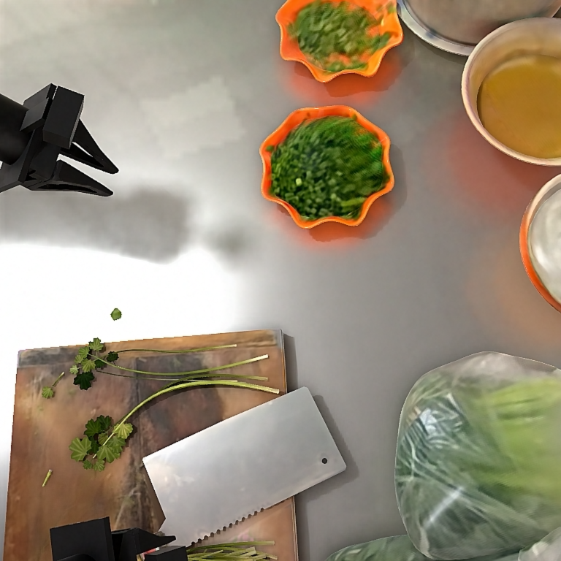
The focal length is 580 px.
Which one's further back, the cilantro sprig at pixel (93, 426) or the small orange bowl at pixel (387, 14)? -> the small orange bowl
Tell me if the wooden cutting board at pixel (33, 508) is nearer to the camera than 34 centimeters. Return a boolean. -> false
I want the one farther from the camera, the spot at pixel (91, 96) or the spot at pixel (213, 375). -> the spot at pixel (91, 96)
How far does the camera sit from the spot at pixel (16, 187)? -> 75.0 centimeters
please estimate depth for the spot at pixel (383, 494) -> 61.9 centimeters
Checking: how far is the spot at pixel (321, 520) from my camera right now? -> 61.6 centimeters
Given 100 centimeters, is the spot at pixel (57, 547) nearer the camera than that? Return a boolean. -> true
